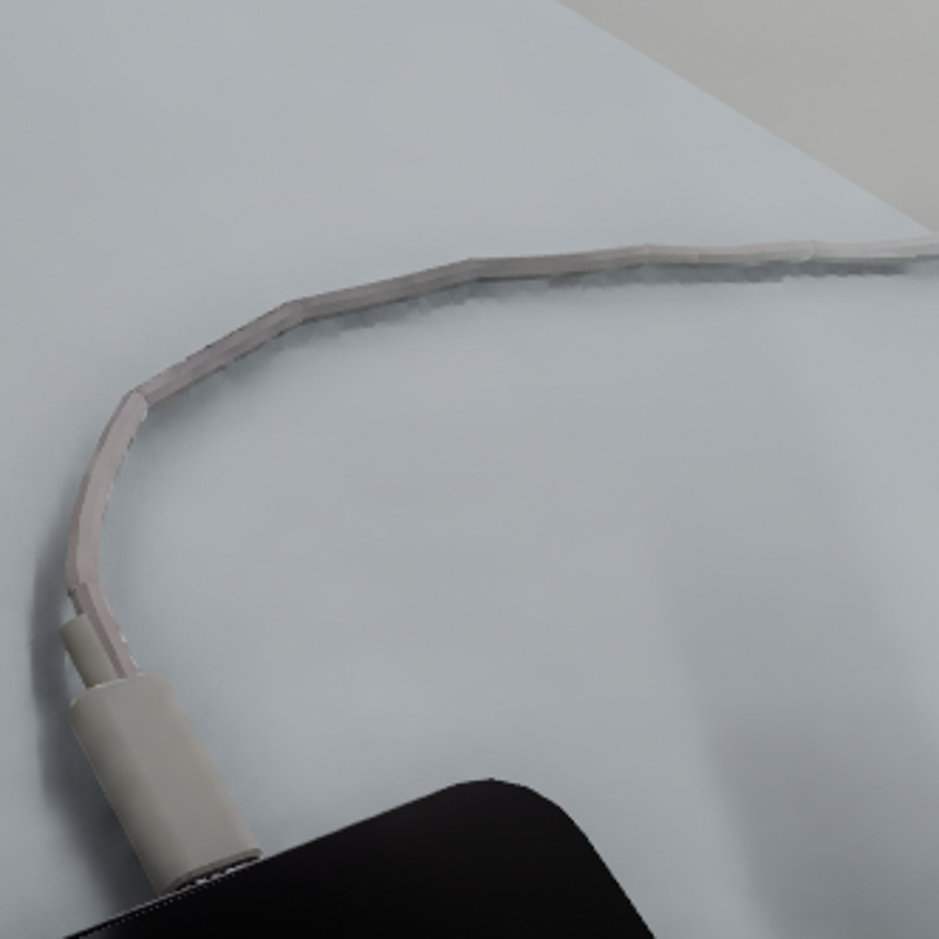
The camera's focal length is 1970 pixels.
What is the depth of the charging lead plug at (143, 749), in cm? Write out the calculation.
True size ≈ 1.0 cm
Edge pixels: (96, 775), (191, 724)
Size in the image = sqrt((191 - 96)^2 + (775 - 724)^2) = 108 px
Depth = focal length * true size / size in the image = 1970 * 1.0 / 108 = 18.2 cm
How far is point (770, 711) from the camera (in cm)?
23.4
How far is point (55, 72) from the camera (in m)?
0.266
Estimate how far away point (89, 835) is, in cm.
18.8
